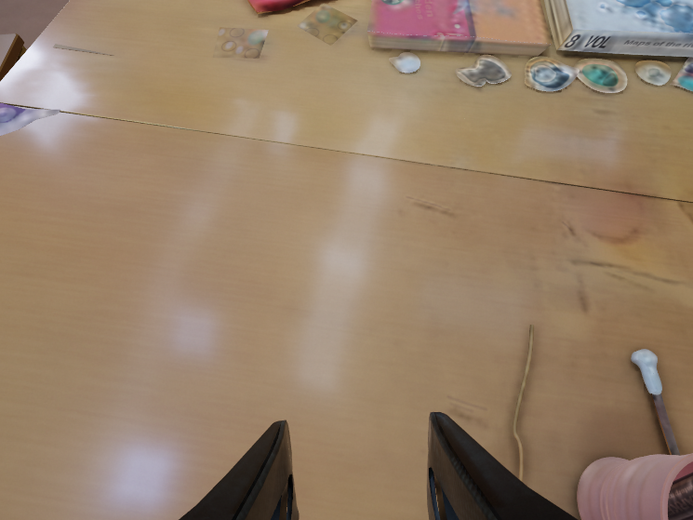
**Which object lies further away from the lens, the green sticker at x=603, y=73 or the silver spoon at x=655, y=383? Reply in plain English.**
Between the green sticker at x=603, y=73 and the silver spoon at x=655, y=383, the more distant from the lens is the green sticker.

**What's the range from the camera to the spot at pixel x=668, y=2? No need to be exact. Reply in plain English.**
The camera's distance to the spot at pixel x=668, y=2 comes out to 49 cm.

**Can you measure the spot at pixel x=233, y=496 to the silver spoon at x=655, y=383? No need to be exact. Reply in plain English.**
Straight-line distance, the spot at pixel x=233, y=496 to the silver spoon at x=655, y=383: 36 cm.

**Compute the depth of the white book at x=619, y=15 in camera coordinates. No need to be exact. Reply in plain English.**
The distance from the camera to the white book at x=619, y=15 is 48 cm.

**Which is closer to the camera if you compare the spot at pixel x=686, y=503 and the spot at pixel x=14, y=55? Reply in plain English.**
Between the spot at pixel x=686, y=503 and the spot at pixel x=14, y=55, the lens is nearest to the spot at pixel x=686, y=503.

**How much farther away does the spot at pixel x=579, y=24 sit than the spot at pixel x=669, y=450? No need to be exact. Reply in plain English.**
Relative to the spot at pixel x=669, y=450, the spot at pixel x=579, y=24 is further back by 20 cm.

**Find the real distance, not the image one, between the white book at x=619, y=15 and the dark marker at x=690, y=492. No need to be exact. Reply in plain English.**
The white book at x=619, y=15 and the dark marker at x=690, y=492 sit about 54 cm from each other.

